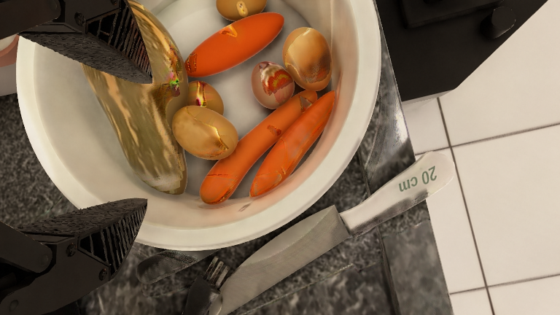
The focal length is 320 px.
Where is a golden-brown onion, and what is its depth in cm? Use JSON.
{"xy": [314, 72], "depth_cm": 26.5}
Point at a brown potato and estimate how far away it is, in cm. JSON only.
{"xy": [200, 127], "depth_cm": 25.4}
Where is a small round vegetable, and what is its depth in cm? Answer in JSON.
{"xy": [269, 84], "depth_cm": 26.8}
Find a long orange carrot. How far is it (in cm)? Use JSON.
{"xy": [285, 157], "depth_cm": 27.2}
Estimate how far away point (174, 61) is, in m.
0.262
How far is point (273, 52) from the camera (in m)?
0.304
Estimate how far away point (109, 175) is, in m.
0.254
